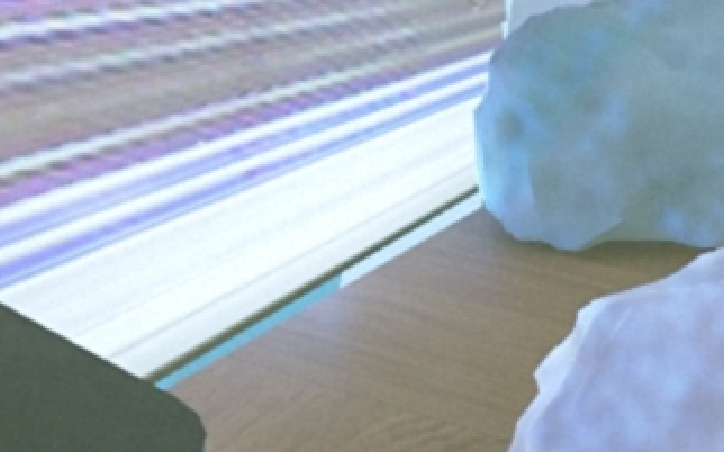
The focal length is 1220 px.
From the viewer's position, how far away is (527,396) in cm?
54.6

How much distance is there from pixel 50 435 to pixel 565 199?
640 mm

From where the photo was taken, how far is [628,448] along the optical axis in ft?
1.040

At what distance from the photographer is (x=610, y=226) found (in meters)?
0.754

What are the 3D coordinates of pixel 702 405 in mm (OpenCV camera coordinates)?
(83, 44, 311)

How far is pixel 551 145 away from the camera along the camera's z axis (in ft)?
2.462

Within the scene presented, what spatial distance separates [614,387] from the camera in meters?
0.326

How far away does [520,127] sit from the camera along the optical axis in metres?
0.758

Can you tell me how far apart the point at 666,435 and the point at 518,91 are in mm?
462

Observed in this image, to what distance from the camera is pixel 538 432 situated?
1.118 feet

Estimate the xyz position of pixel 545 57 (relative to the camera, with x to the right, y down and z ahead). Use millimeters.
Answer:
(110, -102, 766)

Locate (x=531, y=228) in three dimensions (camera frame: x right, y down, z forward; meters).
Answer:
(0.101, 0.002, 0.753)

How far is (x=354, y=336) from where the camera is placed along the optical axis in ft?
1.942

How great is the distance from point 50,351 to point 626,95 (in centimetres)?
65.2

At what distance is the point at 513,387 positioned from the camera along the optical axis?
0.554m
